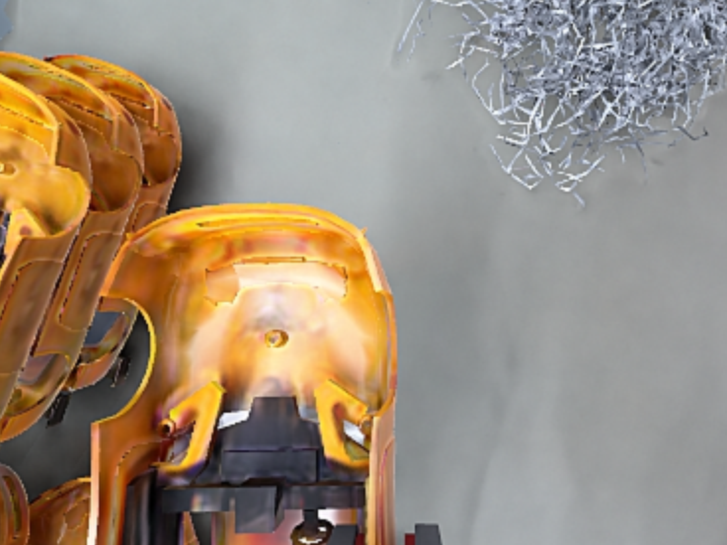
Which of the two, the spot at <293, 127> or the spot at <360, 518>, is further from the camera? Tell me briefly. The more distant is the spot at <293, 127>.
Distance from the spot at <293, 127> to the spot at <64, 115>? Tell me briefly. It comes to 80 mm.
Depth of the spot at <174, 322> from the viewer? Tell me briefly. The depth is 93 mm.
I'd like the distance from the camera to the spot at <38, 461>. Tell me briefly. It's roughly 218 mm from the lens.
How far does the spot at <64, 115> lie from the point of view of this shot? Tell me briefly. I'd say 127 mm.
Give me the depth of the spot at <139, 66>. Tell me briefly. Maybe 188 mm.
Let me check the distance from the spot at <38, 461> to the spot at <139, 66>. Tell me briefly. About 199 mm.
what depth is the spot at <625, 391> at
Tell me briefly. It's 169 mm away.
